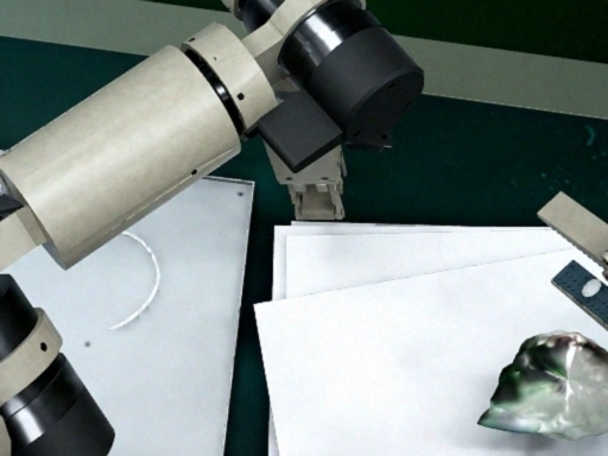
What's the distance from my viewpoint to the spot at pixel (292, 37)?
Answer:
Around 0.95 m.
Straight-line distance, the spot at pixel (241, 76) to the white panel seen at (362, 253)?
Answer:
Around 0.35 m.
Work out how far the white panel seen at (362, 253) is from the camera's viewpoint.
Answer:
Around 1.26 m.
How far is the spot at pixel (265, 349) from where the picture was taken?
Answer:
Around 1.23 m.
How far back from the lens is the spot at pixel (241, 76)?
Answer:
Around 0.93 m.
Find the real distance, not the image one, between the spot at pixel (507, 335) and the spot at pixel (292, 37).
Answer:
Around 0.36 m.
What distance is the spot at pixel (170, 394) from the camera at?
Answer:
Around 1.24 m.
